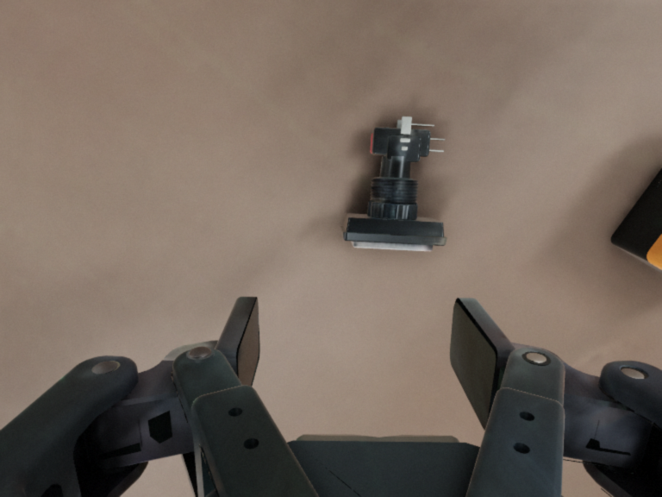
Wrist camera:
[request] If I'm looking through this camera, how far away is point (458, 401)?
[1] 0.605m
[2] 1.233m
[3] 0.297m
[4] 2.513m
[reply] 3
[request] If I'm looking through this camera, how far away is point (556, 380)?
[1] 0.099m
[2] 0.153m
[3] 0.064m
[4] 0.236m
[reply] 1
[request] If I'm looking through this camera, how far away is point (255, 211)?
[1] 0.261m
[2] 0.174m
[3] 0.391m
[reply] 1
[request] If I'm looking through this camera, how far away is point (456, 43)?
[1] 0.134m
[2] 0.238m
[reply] 2
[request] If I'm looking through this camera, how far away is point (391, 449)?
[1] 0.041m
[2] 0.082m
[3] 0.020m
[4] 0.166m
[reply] 2
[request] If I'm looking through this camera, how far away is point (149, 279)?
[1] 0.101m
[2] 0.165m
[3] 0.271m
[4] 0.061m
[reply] 3
